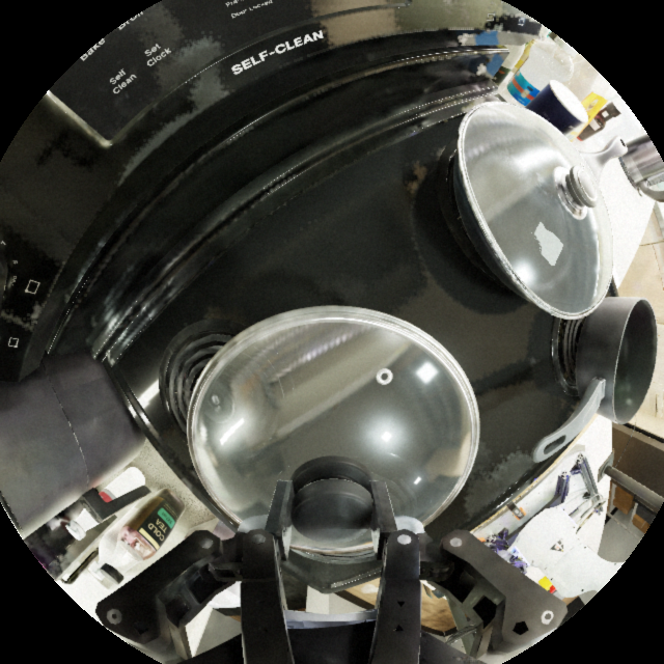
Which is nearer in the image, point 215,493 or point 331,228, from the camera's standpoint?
point 215,493

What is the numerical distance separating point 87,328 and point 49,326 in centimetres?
8.4

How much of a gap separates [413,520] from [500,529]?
2.026 ft

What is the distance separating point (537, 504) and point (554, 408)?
0.372 meters

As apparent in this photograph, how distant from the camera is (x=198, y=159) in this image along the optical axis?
0.525 feet

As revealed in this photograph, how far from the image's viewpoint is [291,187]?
0.246m

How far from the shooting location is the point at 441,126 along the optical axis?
24.4 centimetres

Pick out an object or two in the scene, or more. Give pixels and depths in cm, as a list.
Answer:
- bottle (141,538): 21.3 cm
- glass lid (266,387): 12.5 cm
- pot (619,356): 24.7 cm

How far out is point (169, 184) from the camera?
162mm

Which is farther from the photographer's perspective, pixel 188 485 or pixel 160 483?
pixel 160 483

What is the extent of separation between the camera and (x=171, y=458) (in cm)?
27.5

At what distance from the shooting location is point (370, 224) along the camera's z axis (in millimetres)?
257

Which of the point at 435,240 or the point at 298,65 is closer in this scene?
the point at 298,65

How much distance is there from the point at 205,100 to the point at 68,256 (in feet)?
0.468

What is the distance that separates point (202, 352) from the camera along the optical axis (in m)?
0.255

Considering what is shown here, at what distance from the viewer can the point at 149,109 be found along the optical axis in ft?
0.256

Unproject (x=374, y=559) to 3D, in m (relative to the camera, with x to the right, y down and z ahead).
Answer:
(0.066, 0.356, 0.287)

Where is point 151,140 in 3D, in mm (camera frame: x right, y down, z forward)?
(-108, -115, 96)
